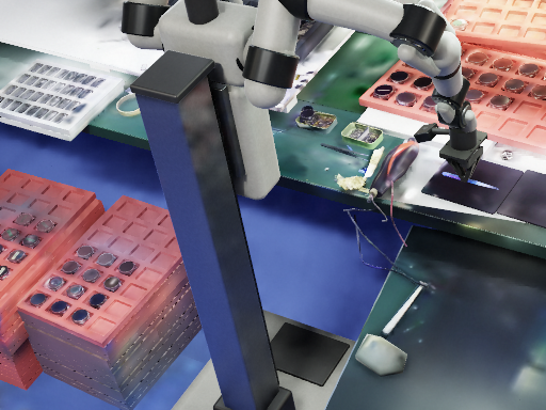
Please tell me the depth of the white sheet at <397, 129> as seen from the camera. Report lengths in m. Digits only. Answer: 2.5
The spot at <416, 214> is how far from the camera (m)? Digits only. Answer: 2.3
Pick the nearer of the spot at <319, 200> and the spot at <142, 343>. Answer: spot at <142, 343>
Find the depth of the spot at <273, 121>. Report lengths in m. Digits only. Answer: 2.6
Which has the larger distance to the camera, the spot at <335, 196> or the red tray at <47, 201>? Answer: red tray at <47, 201>
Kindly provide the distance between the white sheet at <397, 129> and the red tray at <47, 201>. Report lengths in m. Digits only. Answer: 1.2
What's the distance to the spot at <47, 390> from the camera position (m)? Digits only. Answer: 3.0
